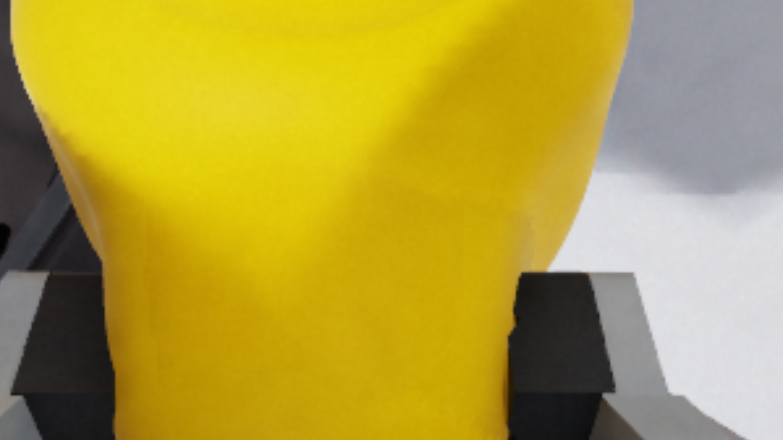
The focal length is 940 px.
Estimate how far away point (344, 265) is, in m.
0.083
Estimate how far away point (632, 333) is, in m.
0.093
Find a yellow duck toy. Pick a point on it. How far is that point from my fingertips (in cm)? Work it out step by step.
Where the fingertips would meet: at (322, 298), depth ≈ 10.8 cm
Yellow duck toy: at (260, 163), depth ≈ 8.5 cm
Forward = object depth - fingertip depth = 8.5 - 10.8 = -2.3 cm
Right of the fingertips ≈ -0.5 cm
Down from the fingertips ≈ -1.4 cm
Straight-line distance = √(forward² + right² + down²) = √((-2.3)² + (-0.5)² + (-1.4)²) = 2.7 cm
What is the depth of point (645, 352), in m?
0.091
